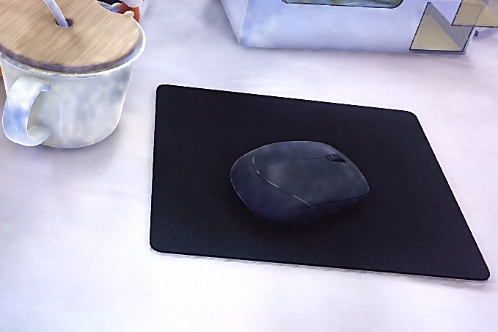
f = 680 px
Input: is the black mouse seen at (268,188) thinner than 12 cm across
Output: yes
